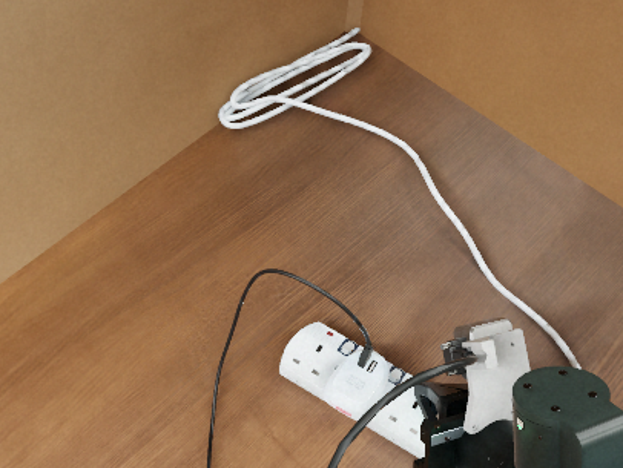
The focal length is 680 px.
Depth to the point at [210, 413], please. Answer in m.
=> 0.645
Depth to the white power cord seen at [316, 56], please. Answer in m.
=> 0.904
Depth to the point at [143, 123], please. Answer in m.
=> 0.746
Depth to the point at [524, 108], please. Answer in m.
=> 0.838
Depth to the point at [125, 184], please. Answer in m.
=> 0.781
Depth to the point at [597, 36], please. Answer in m.
=> 0.719
